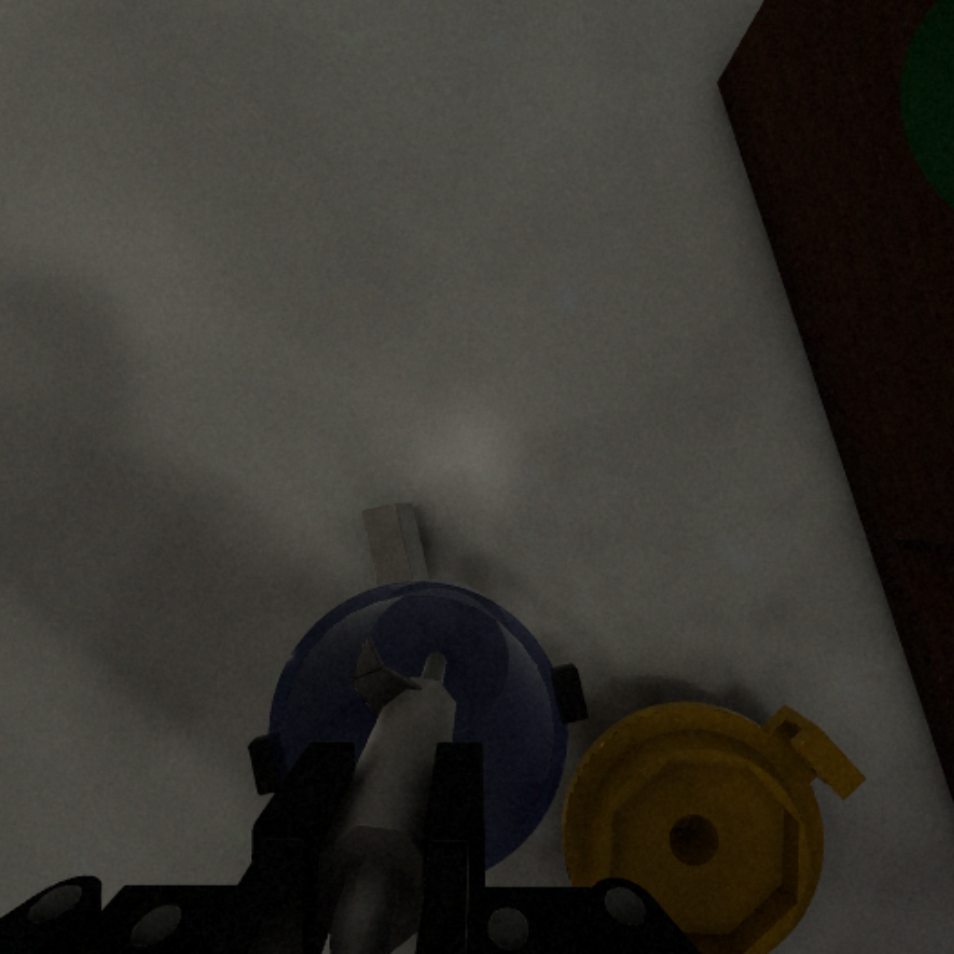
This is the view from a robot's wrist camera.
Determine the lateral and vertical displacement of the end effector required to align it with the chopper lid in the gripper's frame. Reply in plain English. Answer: Slide 7.5 cm to the right and 4.9 cm down.
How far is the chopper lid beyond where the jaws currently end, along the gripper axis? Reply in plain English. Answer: 5.0 cm from the fingertips.
